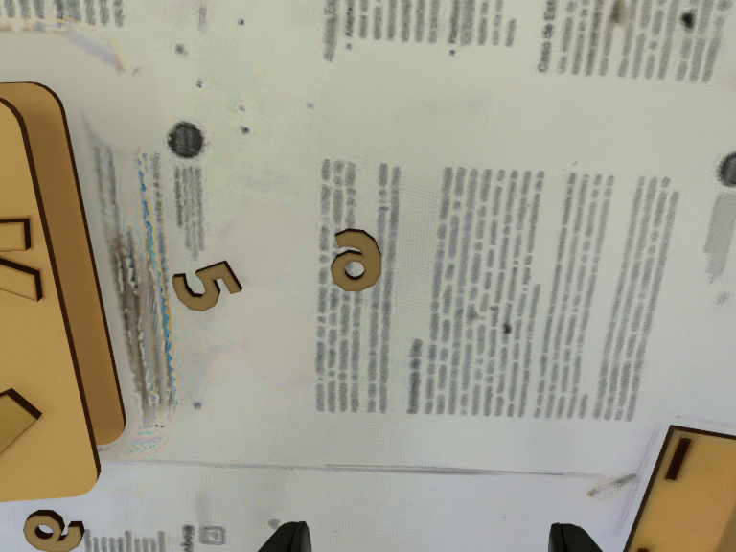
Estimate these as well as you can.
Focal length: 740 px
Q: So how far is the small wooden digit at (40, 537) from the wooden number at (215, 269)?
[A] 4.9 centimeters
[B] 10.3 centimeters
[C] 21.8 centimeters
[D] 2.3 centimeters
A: B
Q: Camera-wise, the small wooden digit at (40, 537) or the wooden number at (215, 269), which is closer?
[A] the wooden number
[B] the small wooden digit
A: A
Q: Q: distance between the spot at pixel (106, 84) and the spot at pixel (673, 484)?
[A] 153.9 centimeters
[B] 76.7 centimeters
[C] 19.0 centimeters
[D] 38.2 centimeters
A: C
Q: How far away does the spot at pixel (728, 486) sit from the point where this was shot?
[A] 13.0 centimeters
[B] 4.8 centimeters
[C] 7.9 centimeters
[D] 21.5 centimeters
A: D
